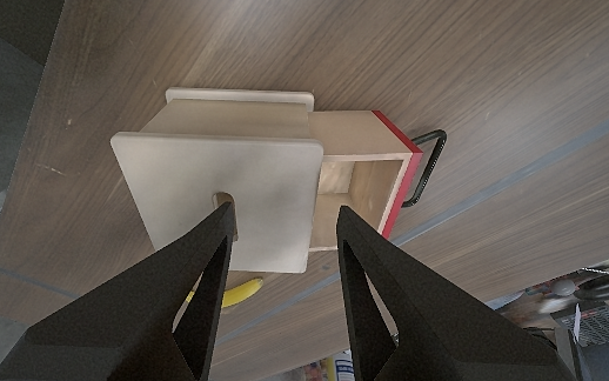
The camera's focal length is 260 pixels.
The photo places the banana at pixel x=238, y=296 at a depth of 0.457 metres.
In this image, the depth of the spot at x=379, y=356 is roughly 0.089 metres.
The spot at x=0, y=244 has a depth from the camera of 0.381 metres.
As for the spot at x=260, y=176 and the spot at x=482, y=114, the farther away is the spot at x=482, y=114.
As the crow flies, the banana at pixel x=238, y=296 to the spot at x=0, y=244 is 0.404 metres.
